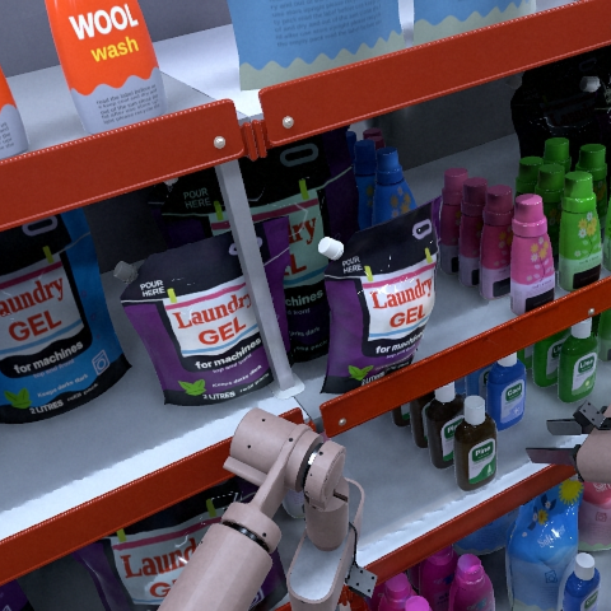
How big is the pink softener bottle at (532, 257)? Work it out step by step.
True span ≈ 15.5 cm
Opposite edges: (531, 310), (534, 194)
Apparent span = √((534 - 531)² + (310 - 194)²) = 116 px
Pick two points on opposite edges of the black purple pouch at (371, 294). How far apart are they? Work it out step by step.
True span ≈ 12.9 cm
Opposite edges: (325, 295), (436, 294)
Apparent span = √((436 - 325)² + (295 - 294)²) = 111 px
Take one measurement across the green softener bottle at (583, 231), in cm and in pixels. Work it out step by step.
True span ≈ 5.4 cm
Opposite edges: (560, 230), (600, 232)
Apparent span = √((600 - 560)² + (232 - 230)²) = 40 px
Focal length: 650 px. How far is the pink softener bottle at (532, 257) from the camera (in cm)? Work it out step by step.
Distance from the camera = focal length · true span / apparent span = 650 · 15.5 / 116 = 86.9 cm
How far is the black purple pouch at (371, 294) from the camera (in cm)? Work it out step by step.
Distance from the camera = focal length · true span / apparent span = 650 · 12.9 / 111 = 75.5 cm
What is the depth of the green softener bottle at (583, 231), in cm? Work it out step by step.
Distance from the camera = focal length · true span / apparent span = 650 · 5.4 / 40 = 87.8 cm
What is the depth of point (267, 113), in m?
0.59
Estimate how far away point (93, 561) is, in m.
0.81
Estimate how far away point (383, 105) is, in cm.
63.5
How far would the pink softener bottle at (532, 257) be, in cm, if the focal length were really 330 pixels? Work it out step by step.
Distance from the camera = focal length · true span / apparent span = 330 · 15.5 / 116 = 44.1 cm
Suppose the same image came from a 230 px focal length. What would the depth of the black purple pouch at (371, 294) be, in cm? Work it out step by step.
Distance from the camera = focal length · true span / apparent span = 230 · 12.9 / 111 = 26.7 cm
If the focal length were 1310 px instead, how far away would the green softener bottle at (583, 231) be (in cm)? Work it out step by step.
Distance from the camera = focal length · true span / apparent span = 1310 · 5.4 / 40 = 176.9 cm
